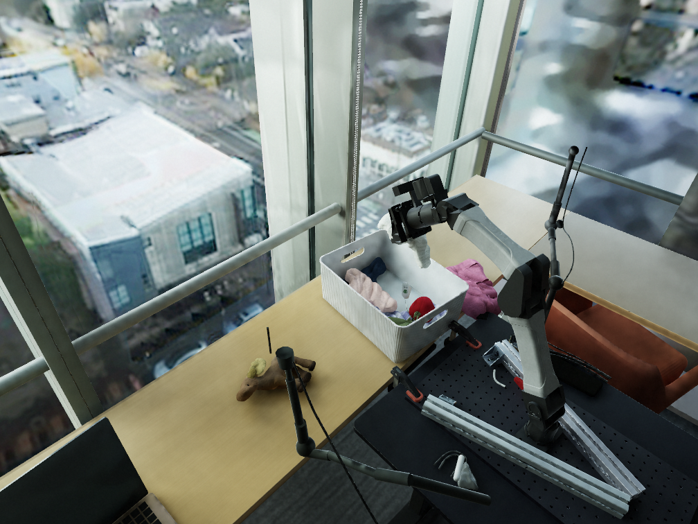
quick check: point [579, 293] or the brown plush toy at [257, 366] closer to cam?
brown plush toy at [257, 366]
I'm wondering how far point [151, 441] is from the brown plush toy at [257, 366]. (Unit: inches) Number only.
12.1
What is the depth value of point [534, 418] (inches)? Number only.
43.0
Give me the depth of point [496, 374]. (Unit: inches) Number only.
51.5
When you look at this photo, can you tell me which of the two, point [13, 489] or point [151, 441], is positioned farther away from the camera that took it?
point [151, 441]
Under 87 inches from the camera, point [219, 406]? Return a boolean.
True
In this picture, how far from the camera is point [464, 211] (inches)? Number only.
42.3
